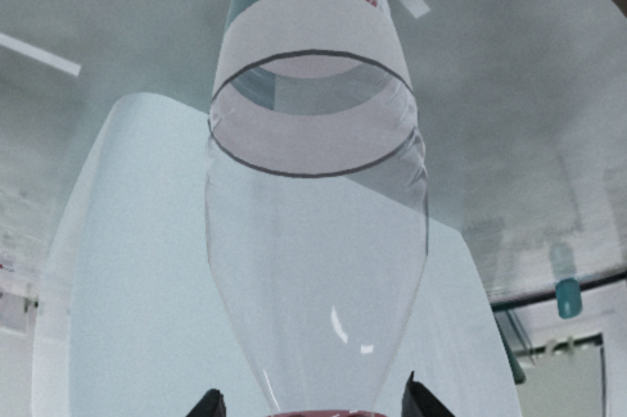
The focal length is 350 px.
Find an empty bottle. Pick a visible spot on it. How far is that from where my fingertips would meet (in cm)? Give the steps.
Where the fingertips would meet: at (314, 402), depth ≈ 8.9 cm
Empty bottle: at (323, 234), depth ≈ 6.4 cm
Forward = object depth - fingertip depth = 6.4 - 8.9 = -2.5 cm
Right of the fingertips ≈ 0.1 cm
Down from the fingertips ≈ -5.5 cm
Straight-line distance = √(forward² + right² + down²) = √((-2.5)² + 0.1² + (-5.5)²) = 6.0 cm
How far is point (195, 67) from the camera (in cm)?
23.4
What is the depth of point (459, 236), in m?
0.59
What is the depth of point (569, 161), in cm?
36.3
